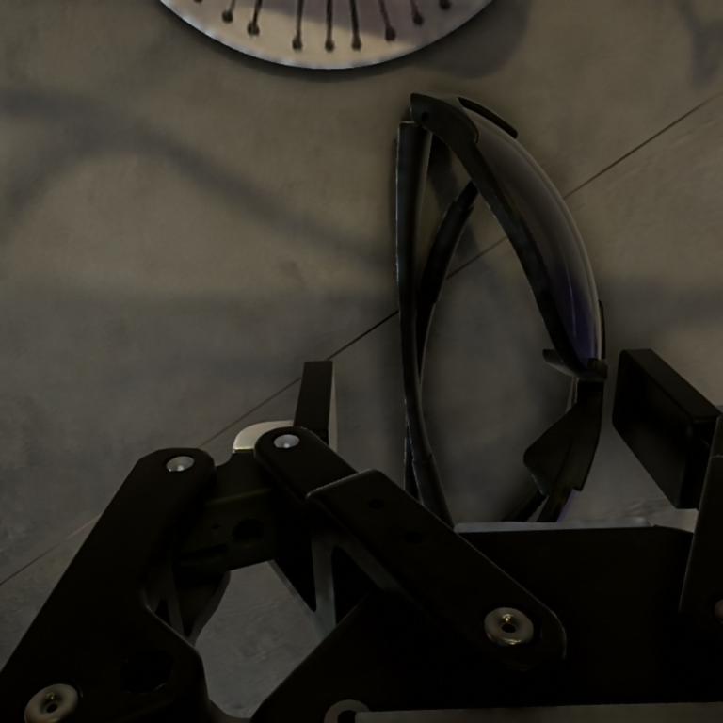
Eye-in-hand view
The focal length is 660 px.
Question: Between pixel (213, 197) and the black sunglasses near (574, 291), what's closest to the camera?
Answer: The black sunglasses near (574, 291) is closer.

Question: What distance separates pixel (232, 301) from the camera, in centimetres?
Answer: Roughly 16.8 centimetres from the viewpoint.

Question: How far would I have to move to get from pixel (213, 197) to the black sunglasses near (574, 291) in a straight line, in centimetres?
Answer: ~8.7 centimetres

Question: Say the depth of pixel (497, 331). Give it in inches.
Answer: It's about 6.7 inches away.

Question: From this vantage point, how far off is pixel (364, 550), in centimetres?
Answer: Roughly 8.6 centimetres from the viewpoint.

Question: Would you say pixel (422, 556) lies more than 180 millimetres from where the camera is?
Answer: no

